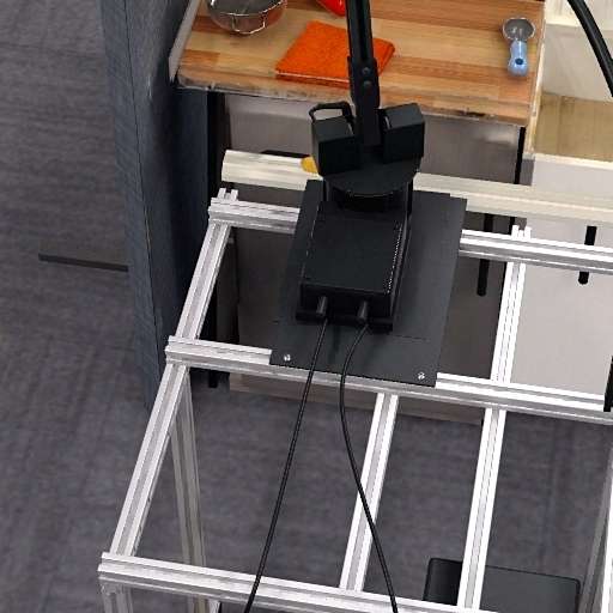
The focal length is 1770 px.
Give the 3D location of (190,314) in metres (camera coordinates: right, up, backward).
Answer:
(-0.117, -0.008, -1.792)

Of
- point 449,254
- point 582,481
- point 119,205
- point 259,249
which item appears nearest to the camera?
point 449,254

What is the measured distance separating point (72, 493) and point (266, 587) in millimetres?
841

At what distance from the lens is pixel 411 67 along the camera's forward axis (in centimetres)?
200.3

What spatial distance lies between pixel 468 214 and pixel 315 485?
0.465 meters

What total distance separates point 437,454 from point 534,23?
631 mm

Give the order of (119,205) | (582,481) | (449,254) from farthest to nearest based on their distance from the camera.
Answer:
(119,205)
(582,481)
(449,254)

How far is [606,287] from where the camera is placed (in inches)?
87.07

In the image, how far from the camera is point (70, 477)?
236.7cm

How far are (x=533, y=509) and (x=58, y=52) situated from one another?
1.162 meters

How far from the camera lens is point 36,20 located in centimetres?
299.2

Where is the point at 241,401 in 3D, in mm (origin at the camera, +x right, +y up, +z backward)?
(-90, -132, -2451)

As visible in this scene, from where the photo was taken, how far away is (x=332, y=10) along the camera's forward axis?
205.1 cm

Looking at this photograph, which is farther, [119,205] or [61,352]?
[119,205]

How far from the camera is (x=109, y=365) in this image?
2.494 metres

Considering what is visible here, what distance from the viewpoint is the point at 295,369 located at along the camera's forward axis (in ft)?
5.615

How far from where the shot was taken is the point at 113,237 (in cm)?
265.8

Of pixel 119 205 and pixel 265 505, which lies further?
pixel 119 205

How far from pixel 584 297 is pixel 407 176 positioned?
1.818 feet

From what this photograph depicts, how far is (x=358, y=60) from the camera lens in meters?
1.696

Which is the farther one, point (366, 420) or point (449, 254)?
point (366, 420)

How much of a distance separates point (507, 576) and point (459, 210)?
0.386 metres

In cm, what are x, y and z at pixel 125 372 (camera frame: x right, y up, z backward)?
(-25.4, -9.3, -248.5)
